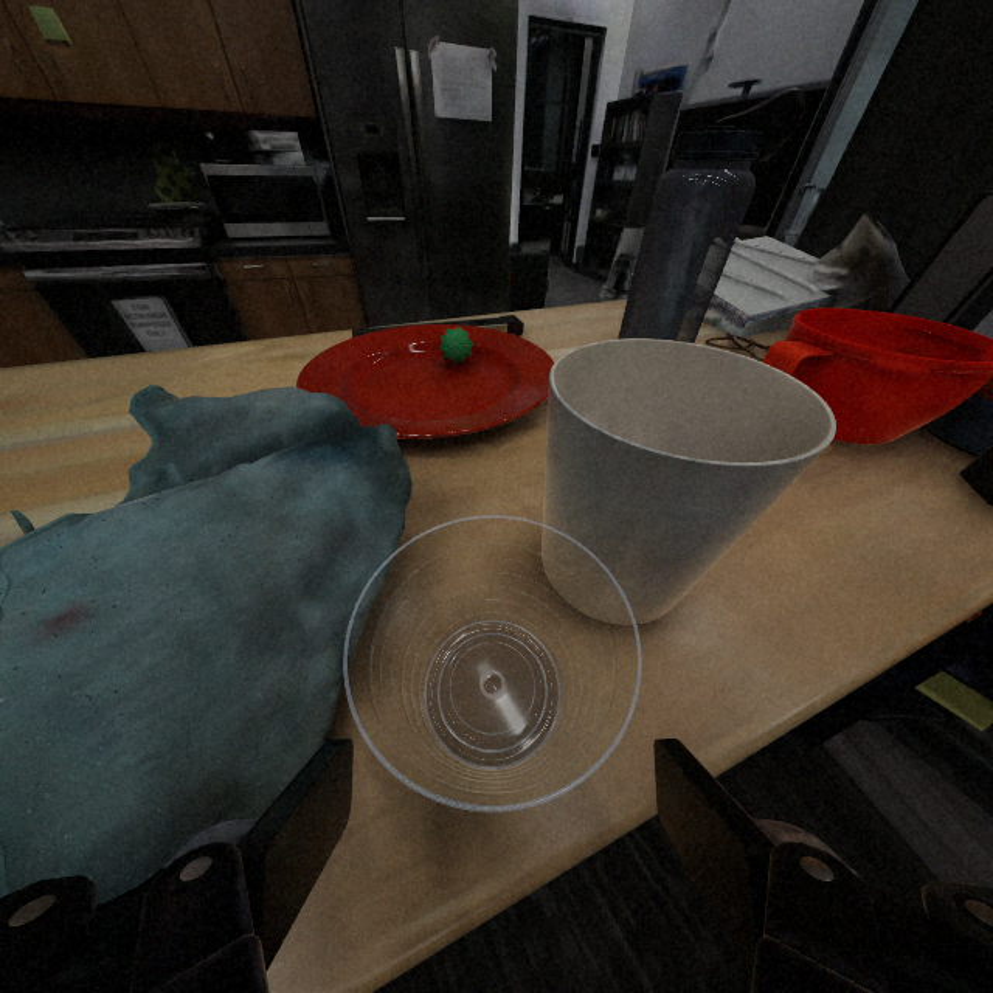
[request] In the wrist view, how should the gripper be shifted to sit in line with the water bottle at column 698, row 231 in meters? Tell me briefly.
[reply] Adjust 0.193 m to the right and 0.361 m up.
[request] Compute the distance between the fingertips and the white cup at column 691, row 427. I need it in meters. Tell me briefly.
[reply] Approximately 0.168 m.
[request] How far should the fingers shift up or down, in the wrist frame, to be in line with pixel column 418, row 923 in meters? Tell me briefly.
[reply] Moving 0.057 m down aligns it.
[request] Which one's closer to my fingers, the clear plastic container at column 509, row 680 or pixel column 849, row 366? Tell me briefly.
[reply] Closer one's the clear plastic container.
[request] Compute the x-y correction (gripper frame, no approach) needed to point the gripper at pixel column 188, row 520. I need it in meters. Reply in plain English.
[reply] Needs 0.117 m to the left and 0.073 m up to point at pixel column 188, row 520.
